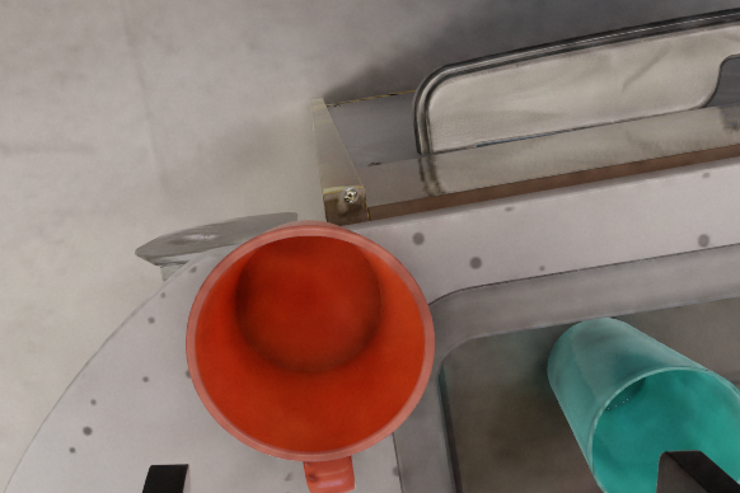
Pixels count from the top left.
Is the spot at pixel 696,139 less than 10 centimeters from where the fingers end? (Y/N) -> N
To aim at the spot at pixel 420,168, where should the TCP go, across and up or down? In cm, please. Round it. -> Right 3 centimeters, then up 4 centimeters
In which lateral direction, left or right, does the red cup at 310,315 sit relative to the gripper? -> Left
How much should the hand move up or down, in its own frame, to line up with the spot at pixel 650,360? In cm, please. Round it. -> Down 1 centimeter
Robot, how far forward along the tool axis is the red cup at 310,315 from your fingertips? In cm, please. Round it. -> Approximately 8 centimeters
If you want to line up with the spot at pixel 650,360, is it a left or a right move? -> Right
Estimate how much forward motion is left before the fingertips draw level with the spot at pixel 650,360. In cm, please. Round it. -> Approximately 9 centimeters
